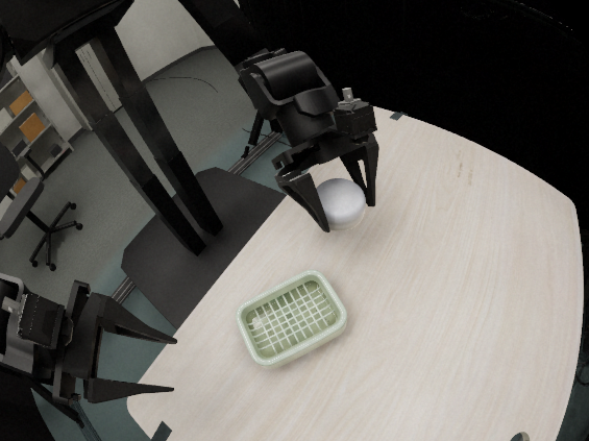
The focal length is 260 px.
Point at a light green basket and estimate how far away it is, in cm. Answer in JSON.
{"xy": [327, 337], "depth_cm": 27.3}
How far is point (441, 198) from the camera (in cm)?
36.5
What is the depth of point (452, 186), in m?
0.373
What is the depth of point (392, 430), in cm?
22.1
